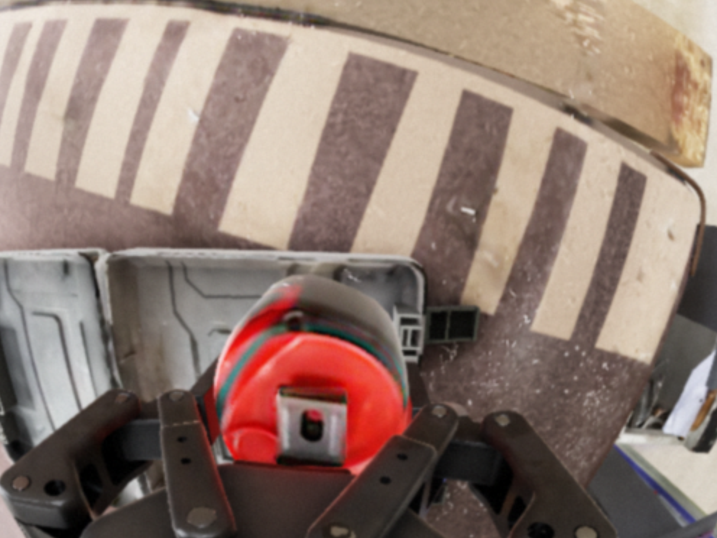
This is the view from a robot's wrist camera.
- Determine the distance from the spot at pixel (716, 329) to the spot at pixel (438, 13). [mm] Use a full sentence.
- The estimated distance from the spot at pixel (438, 13) to the spot at pixel (716, 329) is 478 mm.
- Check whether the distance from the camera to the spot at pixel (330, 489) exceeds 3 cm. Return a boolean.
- true
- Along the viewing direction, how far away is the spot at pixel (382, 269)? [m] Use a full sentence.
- The spot at pixel (382, 269) sits 0.250 m from the camera.
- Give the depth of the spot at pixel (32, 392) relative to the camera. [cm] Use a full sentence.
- From the viewpoint of this photo, the spot at pixel (32, 392) is 28.8 cm away.
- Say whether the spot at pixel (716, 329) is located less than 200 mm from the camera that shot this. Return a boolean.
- false
